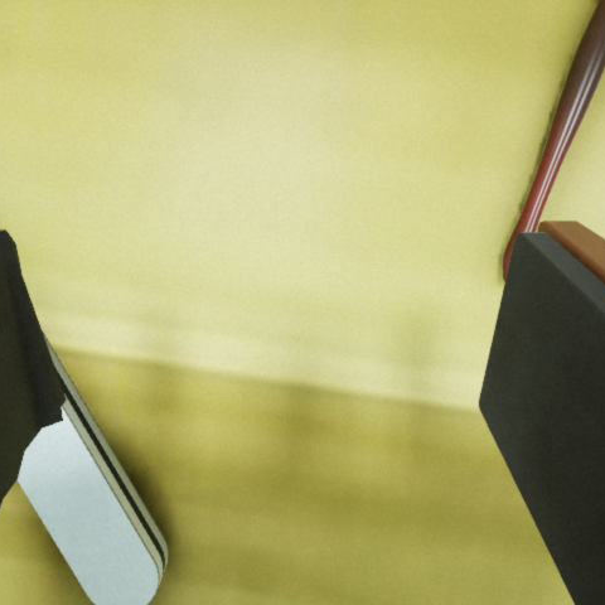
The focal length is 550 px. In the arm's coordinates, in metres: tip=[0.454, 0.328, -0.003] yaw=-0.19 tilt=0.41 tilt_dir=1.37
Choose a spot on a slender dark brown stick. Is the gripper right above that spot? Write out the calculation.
Slender dark brown stick: at (600, 42)
Going straight down, the gripper lands at: (272, 287)
Error right in the image ~ 0.077 m
Error up in the image ~ 0.059 m
Image right, in the arm's axes = (cos(yaw), sin(yaw)) = (cos(-0.19), sin(-0.19)) = (0.982, -0.189)
Image up, in the arm's axes = (-sin(yaw), cos(yaw)) = (0.189, 0.982)
Move = error right * image right + error up * image up = 0.077 * (0.982, -0.189) + 0.059 * (0.189, 0.982) = (0.087, 0.043) m
New position = tip + move = (0.454, 0.328) + (0.087, 0.043) = (0.541, 0.371) m
Length of the move = sqrt(0.087**2 + 0.043**2) = 0.097 m
Lined up (within 0.02 m)? 0.097 >= 0.02, so no
